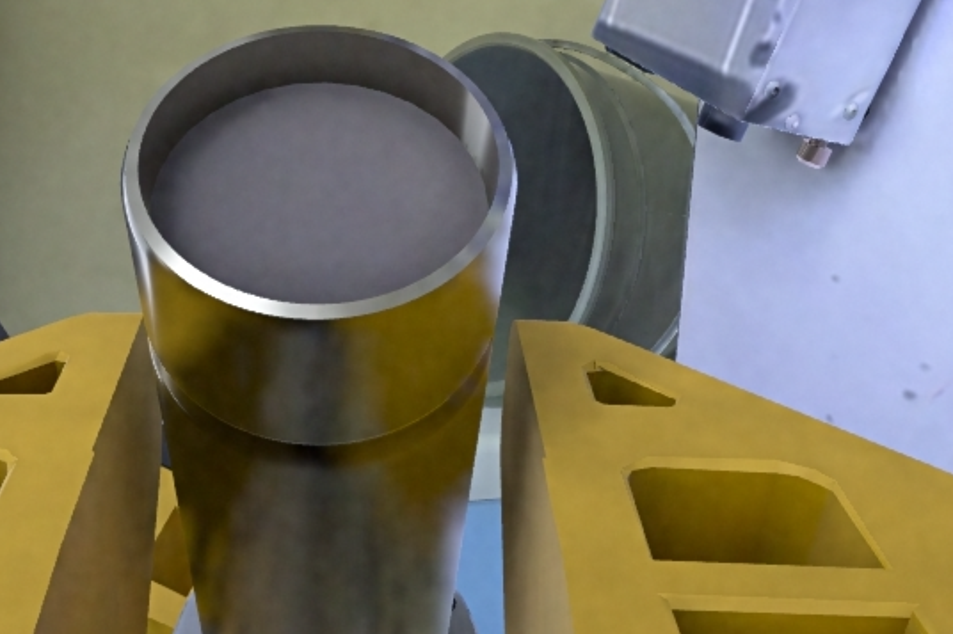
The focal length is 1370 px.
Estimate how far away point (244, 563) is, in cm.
8.7
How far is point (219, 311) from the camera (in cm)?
6.6
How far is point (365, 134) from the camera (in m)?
0.078
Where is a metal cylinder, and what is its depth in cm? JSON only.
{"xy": [301, 194], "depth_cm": 7.5}
